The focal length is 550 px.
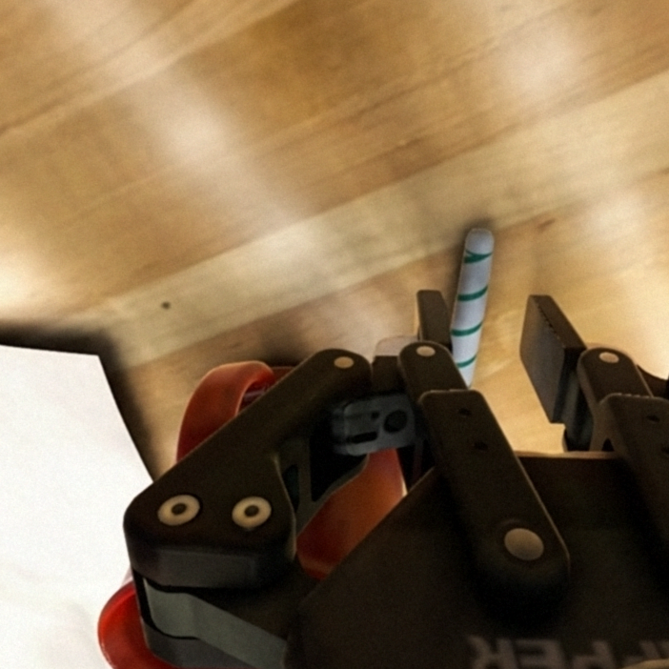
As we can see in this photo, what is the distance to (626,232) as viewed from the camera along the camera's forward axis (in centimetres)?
16.1

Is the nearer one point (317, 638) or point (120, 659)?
point (317, 638)

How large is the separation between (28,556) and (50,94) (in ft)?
0.714

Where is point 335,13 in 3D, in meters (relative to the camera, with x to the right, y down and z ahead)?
(0.001, -0.080, 0.136)

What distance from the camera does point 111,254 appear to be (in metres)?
0.182

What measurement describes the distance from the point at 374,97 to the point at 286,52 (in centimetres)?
2.5

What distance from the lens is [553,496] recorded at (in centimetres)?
8.5

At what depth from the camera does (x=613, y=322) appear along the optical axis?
18.0cm

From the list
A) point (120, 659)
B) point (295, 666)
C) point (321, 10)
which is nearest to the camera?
point (295, 666)

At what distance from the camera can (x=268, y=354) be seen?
0.200 meters

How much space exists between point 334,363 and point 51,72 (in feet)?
0.361

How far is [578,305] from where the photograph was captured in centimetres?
17.7

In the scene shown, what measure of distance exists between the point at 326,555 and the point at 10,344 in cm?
13.7

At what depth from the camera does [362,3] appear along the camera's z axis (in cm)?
13.4

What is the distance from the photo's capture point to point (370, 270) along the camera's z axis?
17.7cm

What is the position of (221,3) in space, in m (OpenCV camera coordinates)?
(-0.027, -0.081, 0.137)

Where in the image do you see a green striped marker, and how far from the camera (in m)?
(471, 299), 0.169 m

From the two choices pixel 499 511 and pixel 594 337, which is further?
pixel 594 337
